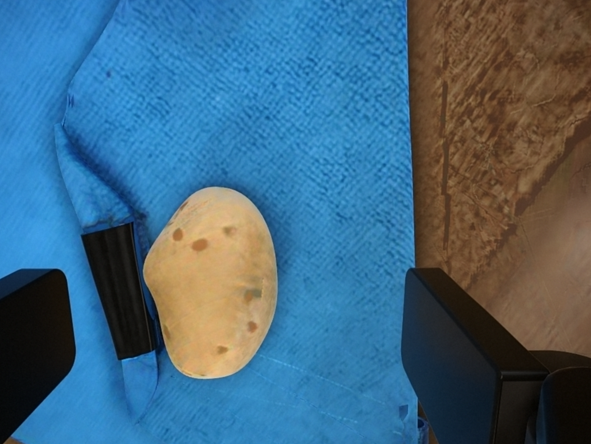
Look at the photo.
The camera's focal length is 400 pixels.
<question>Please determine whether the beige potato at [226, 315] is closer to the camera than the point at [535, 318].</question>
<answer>yes</answer>
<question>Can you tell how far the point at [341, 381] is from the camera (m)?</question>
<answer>around 0.154 m</answer>
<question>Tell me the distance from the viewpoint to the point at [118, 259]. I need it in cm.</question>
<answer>around 13.9 cm</answer>
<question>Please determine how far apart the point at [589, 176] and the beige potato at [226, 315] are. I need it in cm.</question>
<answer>around 13.8 cm</answer>
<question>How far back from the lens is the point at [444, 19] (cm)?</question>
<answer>around 13.4 cm</answer>
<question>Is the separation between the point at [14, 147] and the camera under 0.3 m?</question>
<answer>yes</answer>
